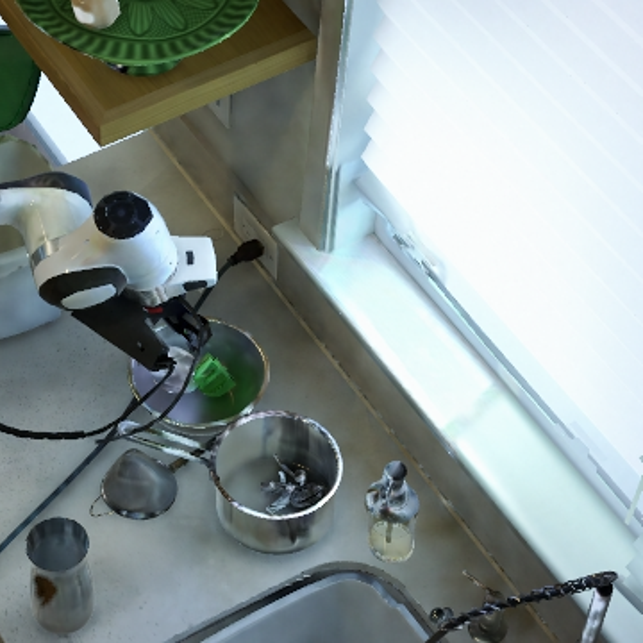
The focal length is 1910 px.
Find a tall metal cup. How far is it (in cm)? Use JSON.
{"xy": [59, 543], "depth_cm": 246.2}
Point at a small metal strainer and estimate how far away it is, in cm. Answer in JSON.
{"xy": [140, 493], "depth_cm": 259.2}
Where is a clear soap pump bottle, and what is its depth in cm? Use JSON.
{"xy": [388, 540], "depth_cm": 248.8}
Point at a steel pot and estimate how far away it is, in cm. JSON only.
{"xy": [243, 438], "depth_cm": 259.6}
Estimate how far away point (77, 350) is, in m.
2.795
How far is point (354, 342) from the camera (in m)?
2.670
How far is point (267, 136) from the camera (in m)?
2.695
